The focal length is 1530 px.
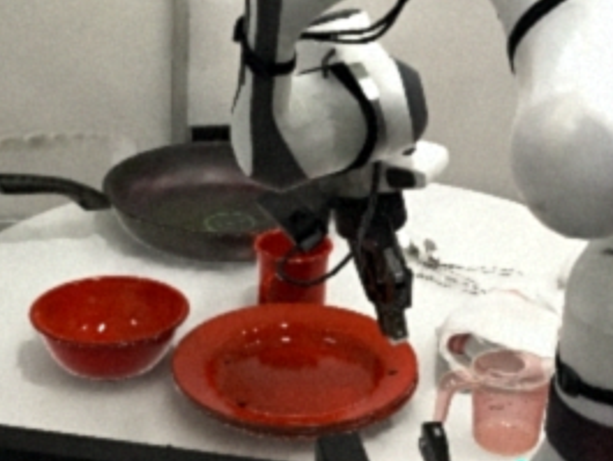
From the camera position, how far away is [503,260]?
197.4cm

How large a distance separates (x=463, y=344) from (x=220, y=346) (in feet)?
0.872

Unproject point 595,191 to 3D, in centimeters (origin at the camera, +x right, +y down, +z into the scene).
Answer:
(16.7, -2.2, 87.6)

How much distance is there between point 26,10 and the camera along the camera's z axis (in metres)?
2.283

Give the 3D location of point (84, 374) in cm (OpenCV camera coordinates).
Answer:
(-22.9, 14.8, 166.1)

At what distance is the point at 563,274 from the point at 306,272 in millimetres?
336

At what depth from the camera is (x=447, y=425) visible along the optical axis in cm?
160.4

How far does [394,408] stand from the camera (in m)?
1.583

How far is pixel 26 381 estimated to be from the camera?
1.673 metres

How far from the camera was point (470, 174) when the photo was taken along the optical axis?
252.8 cm

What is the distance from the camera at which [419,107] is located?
4.653 feet

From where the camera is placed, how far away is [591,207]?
882 millimetres
